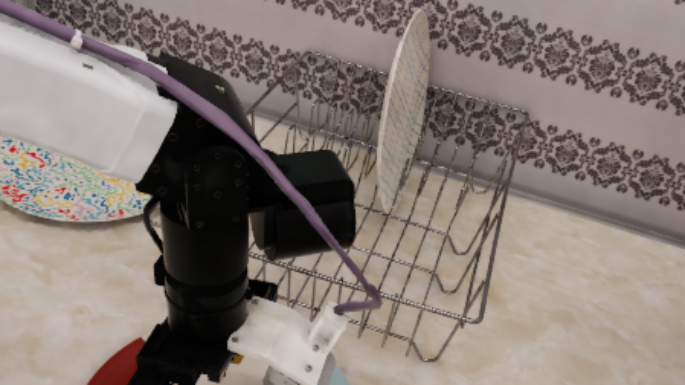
the depth at the metal wire dish rack located at 472,321? Answer in a sentence.
I'd say 578 millimetres.
Determine the distance from the metal wire dish rack located at 472,321 to the point at 20,349. Answer in a sentence.
I'd say 417 millimetres.
How far from the point at 376,130 is the point at 430,115? Tell me briefly.
approx 99 millimetres
Compare the depth of the point at 20,349 and the point at 164,110. Which is farther? Answer in a sentence.
The point at 20,349 is deeper.
The point at 633,361 — depth? Tell me briefly.
Close to 739 millimetres.
Does the point at 524,370 or the point at 430,115 sit farther from the camera? Answer in a sentence.
I think the point at 430,115.
What is the depth value of the point at 218,181? Tell me briefly.
Estimated at 384 millimetres.
